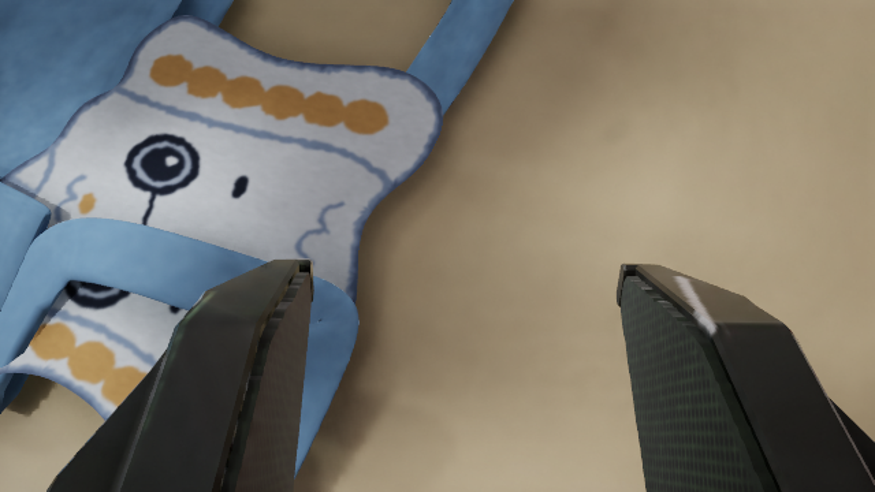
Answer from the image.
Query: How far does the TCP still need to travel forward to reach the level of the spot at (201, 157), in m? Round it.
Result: 0.10 metres
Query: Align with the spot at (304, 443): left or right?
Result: Left
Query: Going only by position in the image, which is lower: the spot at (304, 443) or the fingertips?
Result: The spot at (304, 443)
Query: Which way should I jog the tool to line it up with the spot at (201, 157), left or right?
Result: Left
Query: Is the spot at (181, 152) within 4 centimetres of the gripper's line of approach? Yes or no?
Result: No
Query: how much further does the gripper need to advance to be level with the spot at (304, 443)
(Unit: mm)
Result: 36 millimetres
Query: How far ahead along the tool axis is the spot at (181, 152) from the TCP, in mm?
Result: 101 millimetres
